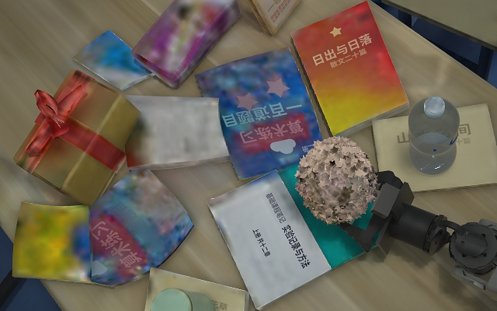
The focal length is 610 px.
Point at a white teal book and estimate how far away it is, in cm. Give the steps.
Position in the image: (288, 258)
Endpoints: (242, 185), (295, 291)
Size in pixels = sqrt((295 - 242)^2 + (291 - 185)^2) = 119 px
Actual size ≈ 20.5 cm
Distance from the camera = focal length * actual size / size in pixels = 610 * 20.5 / 119 = 105.1 cm
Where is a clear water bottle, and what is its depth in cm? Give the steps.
Position in the image: (435, 135)
Endpoints: (409, 136), (457, 136)
Size in pixels = 457 - 409 = 48 px
Actual size ≈ 6.8 cm
Distance from the camera = focal length * actual size / size in pixels = 610 * 6.8 / 48 = 86.4 cm
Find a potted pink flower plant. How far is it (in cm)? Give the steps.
Position in the image: (349, 186)
Endpoints: (309, 150), (365, 211)
Size in pixels = sqrt((365 - 309)^2 + (211 - 150)^2) = 83 px
Actual size ≈ 12.2 cm
Distance from the camera = focal length * actual size / size in pixels = 610 * 12.2 / 83 = 89.7 cm
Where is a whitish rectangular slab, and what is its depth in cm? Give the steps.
Position in the image: (158, 130)
Endpoints: (131, 132), (222, 129)
Size in pixels = sqrt((222 - 131)^2 + (132 - 129)^2) = 91 px
Actual size ≈ 17.8 cm
Distance from the camera = focal length * actual size / size in pixels = 610 * 17.8 / 91 = 119.3 cm
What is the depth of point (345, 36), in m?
1.12
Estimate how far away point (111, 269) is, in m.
1.09
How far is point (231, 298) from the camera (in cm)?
102.1
